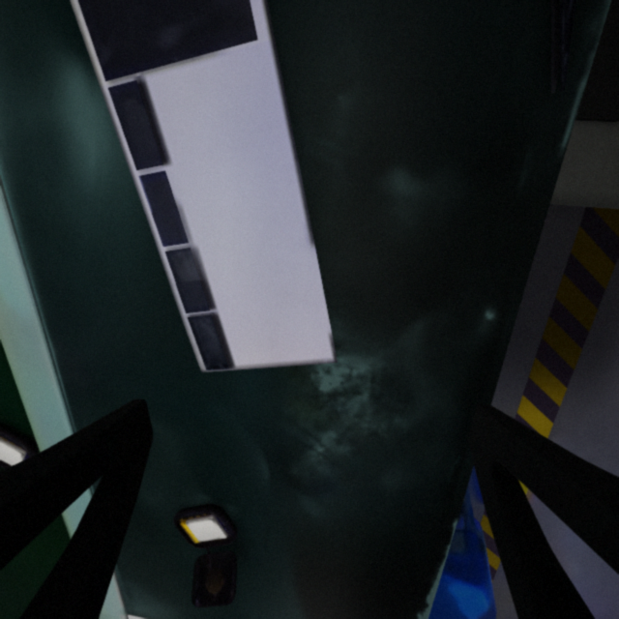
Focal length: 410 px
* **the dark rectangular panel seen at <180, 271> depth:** 0.25 m
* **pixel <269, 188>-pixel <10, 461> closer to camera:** pixel <269, 188>
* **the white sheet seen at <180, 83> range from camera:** 0.20 m
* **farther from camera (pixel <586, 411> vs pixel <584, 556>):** pixel <584, 556>
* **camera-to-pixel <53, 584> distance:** 0.09 m
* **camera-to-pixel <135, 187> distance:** 0.23 m
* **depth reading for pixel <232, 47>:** 0.19 m
